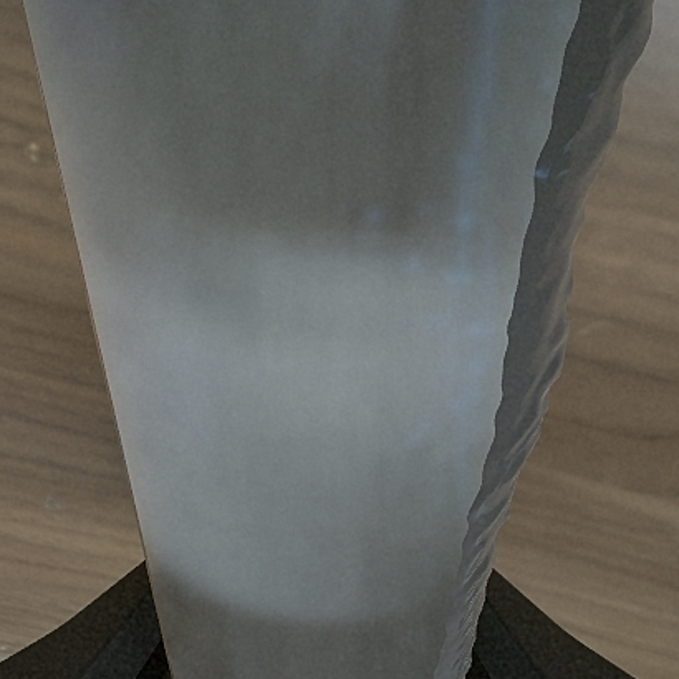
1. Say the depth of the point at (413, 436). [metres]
0.049 metres
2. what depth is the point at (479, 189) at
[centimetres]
3.9 centimetres
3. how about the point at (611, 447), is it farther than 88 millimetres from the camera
yes
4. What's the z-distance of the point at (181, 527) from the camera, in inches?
2.3 inches
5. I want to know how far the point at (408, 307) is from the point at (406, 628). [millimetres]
39 millimetres
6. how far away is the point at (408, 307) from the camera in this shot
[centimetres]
4.2 centimetres
